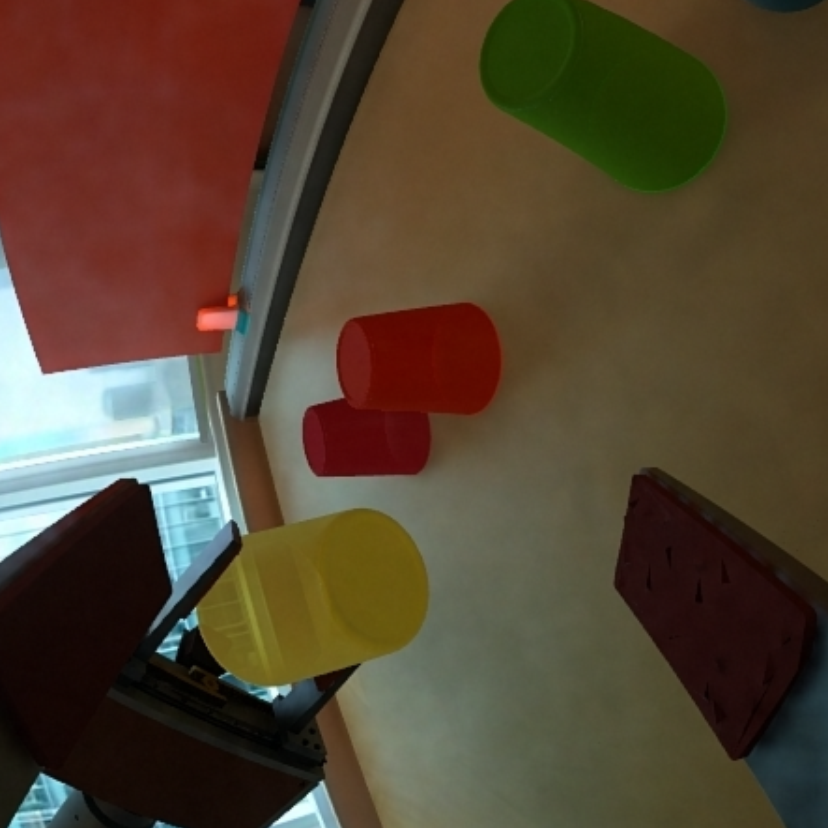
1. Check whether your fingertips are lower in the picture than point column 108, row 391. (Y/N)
Y
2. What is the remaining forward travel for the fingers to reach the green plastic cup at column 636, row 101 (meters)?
0.085 metres
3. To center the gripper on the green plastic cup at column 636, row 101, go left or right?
Right
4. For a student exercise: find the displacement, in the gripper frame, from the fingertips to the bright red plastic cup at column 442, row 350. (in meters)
0.030 metres to the right, 0.014 metres up and 0.210 metres forward
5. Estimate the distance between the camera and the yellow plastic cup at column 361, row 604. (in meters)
0.165 metres
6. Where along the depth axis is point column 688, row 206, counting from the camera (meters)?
0.156 metres
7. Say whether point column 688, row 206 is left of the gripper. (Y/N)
N
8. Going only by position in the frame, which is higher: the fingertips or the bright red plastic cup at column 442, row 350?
The bright red plastic cup at column 442, row 350
